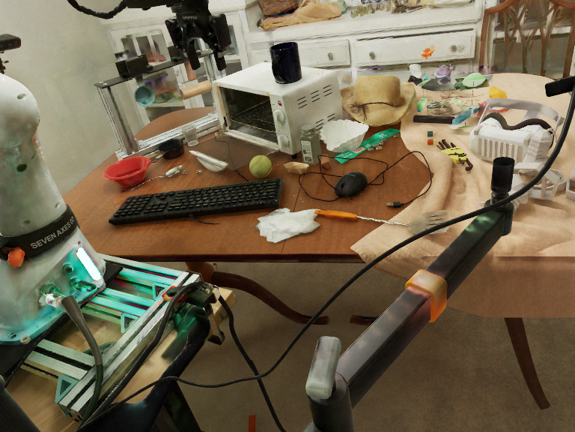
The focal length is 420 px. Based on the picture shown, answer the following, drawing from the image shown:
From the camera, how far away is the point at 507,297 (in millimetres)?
812

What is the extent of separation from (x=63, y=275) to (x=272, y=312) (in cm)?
120.4

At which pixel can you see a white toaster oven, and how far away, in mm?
(242, 93), 1451 mm

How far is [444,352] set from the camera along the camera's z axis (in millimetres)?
1534

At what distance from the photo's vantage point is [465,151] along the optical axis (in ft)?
3.572

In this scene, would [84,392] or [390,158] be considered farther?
[390,158]

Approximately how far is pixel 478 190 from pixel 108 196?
40.02 inches

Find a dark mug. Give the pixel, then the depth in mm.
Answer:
(288,57), 1179 mm

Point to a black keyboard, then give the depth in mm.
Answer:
(260, 199), 1057 mm

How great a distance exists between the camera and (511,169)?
1.135ft

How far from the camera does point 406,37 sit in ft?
7.756

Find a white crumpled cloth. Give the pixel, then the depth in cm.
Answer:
(276, 222), 98.9 cm

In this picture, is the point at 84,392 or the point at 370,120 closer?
the point at 84,392

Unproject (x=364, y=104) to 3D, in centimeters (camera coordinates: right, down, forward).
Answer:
(24.7, -35.4, 134.8)

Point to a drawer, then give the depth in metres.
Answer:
(454,51), 2.320 metres

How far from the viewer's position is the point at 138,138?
1655 millimetres

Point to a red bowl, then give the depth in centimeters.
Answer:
(136, 173), 125.7 centimeters

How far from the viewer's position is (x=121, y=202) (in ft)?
4.021

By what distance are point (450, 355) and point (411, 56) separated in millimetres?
1666

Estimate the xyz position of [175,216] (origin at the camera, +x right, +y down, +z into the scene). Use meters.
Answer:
(-0.287, 0.001, 1.086)

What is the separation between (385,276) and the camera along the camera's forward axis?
190.8cm

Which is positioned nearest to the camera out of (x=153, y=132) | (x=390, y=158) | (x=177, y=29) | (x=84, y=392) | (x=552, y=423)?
(x=84, y=392)

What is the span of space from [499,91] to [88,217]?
1319mm
